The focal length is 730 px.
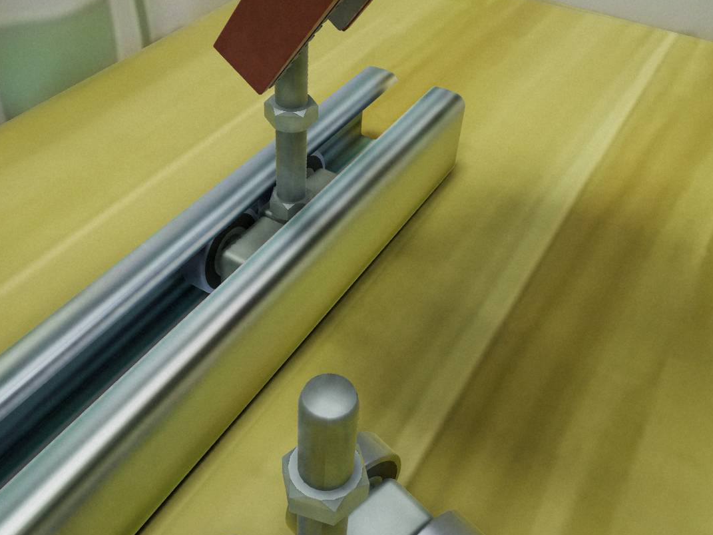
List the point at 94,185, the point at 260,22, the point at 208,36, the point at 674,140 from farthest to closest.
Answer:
the point at 208,36, the point at 674,140, the point at 94,185, the point at 260,22

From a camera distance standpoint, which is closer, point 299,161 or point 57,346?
point 57,346

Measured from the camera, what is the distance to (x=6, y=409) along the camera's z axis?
7.44 inches

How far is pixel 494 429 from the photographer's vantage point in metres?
0.24

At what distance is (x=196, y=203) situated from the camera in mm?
255

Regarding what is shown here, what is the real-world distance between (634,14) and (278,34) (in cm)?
37.5

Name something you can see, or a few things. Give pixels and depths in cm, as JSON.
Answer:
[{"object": "silver metal rail", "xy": [148, 364], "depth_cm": 20.0}]

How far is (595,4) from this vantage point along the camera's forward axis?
0.50 metres

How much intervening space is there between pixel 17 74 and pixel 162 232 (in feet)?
0.63

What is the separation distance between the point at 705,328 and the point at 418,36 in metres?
0.26

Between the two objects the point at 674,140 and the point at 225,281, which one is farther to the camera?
the point at 674,140

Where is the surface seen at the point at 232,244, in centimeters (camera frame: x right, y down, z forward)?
(-4.4, -0.8, 25.8)

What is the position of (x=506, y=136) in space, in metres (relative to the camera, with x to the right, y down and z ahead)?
(0.077, -0.067, 0.374)

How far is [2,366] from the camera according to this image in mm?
196

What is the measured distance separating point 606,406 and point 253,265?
0.13m

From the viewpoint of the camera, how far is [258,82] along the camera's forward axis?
207mm

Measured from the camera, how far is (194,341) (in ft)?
0.68

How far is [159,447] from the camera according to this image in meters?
0.20
